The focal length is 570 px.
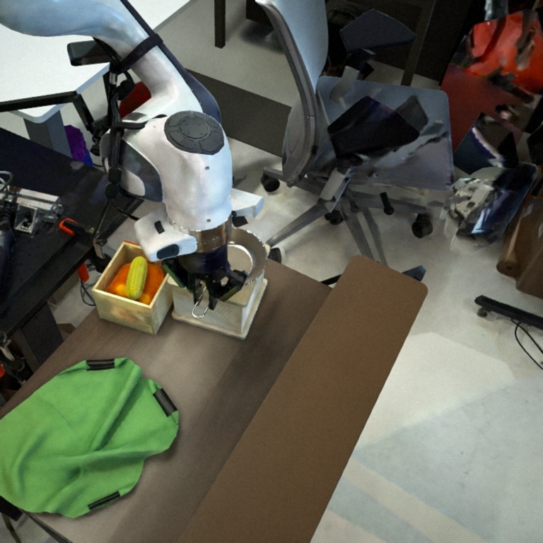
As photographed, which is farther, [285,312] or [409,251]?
[409,251]

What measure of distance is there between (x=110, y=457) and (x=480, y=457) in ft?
3.977

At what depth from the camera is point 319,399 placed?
860mm

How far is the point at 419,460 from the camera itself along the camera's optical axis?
1662 millimetres

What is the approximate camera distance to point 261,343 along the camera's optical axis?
1062 millimetres

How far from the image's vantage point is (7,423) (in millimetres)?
929

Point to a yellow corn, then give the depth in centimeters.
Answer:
[136,266], 103.8 centimeters

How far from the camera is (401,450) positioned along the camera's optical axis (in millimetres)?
1678

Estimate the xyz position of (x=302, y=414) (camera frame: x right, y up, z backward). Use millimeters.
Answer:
(46, -213, -843)

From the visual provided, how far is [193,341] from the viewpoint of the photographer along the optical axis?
41.57 inches

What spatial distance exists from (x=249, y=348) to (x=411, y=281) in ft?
1.055

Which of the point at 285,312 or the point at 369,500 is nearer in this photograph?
the point at 285,312

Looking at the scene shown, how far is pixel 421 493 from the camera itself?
1.604 metres

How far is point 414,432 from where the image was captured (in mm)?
1715

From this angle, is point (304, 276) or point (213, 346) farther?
point (304, 276)

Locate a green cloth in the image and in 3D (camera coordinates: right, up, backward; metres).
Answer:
[66,442], at (-0.332, -0.277, -0.917)

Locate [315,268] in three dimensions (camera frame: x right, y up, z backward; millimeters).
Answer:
(163, 12, -2080)

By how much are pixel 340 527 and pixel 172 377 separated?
815 mm

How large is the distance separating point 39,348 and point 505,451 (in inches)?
52.96
